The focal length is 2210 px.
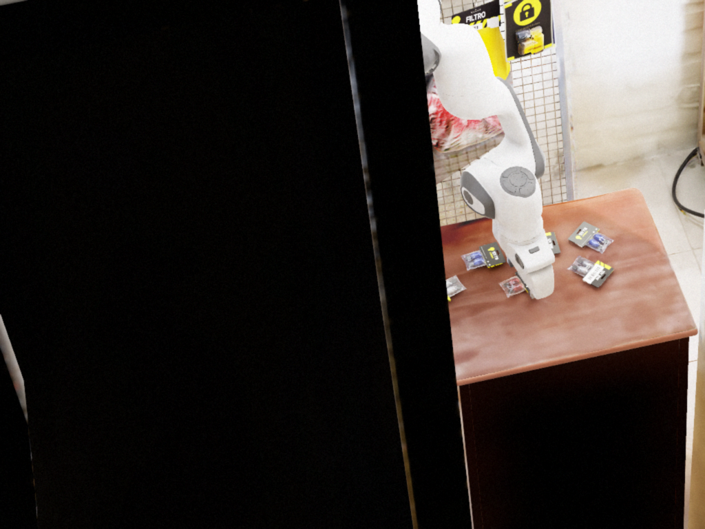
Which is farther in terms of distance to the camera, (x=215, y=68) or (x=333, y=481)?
(x=333, y=481)

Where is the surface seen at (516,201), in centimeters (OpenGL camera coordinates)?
(31.1, 11.9, -418.2)

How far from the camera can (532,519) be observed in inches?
185.45

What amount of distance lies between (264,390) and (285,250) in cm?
38.5

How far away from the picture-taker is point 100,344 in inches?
153.92

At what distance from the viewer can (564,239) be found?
4489 millimetres

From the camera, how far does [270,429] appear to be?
418.5cm

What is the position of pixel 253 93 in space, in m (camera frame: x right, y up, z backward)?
(-0.157, 0.272, -3.517)

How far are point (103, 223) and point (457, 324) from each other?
95.2 centimetres

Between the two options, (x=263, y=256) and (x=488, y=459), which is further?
(x=488, y=459)

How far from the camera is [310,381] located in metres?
4.099

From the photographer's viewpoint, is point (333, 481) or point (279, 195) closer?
point (279, 195)

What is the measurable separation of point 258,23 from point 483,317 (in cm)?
115.7

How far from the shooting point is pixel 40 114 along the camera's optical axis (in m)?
3.467

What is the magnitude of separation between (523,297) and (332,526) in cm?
60.4

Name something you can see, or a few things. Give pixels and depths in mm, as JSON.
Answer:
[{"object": "grey wire grid rack", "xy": [564, 118], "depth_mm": 5322}, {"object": "packet", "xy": [586, 232], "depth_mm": 4483}, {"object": "black yellow pack", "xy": [529, 25], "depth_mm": 5090}]

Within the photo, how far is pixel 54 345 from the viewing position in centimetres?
388.8

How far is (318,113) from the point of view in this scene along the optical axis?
3.577 metres
